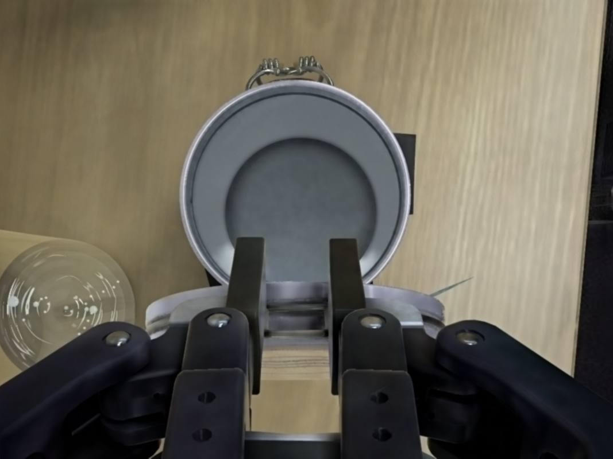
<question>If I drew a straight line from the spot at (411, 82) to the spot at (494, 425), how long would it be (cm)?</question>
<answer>32.3 cm.</answer>
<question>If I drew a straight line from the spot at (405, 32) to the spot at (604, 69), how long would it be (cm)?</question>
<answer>75.8 cm.</answer>
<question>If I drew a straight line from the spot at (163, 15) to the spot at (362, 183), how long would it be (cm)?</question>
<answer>15.5 cm.</answer>
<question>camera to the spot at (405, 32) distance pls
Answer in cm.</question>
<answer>45.4 cm.</answer>
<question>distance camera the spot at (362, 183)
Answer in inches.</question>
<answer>17.7 in.</answer>
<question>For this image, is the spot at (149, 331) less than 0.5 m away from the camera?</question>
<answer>Yes.</answer>
